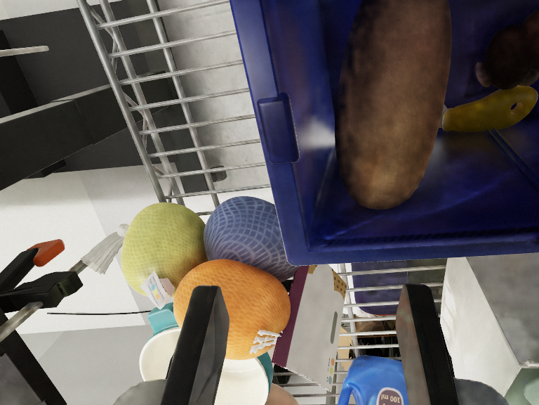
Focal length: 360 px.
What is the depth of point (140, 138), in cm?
29.5
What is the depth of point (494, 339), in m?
0.22
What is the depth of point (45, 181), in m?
1.20
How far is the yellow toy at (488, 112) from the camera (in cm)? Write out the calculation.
Real size ≈ 2.1 cm
Edge pixels: (484, 97), (492, 127)
Size in pixels = sqrt((492 - 484)^2 + (127 - 97)^2) = 31 px
Depth = focal length * real size / size in pixels = 360 * 2.1 / 31 = 24.4 cm
